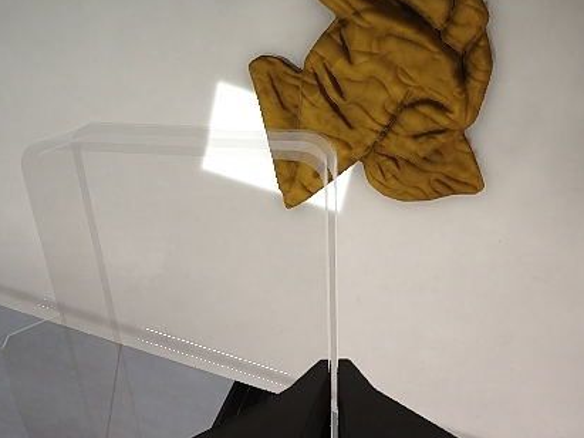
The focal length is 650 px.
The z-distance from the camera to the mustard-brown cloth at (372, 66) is 32 cm.
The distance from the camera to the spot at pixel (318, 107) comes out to 34 cm.
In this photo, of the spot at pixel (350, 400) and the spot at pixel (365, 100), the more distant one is the spot at pixel (365, 100).
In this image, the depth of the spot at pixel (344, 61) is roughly 33 cm.
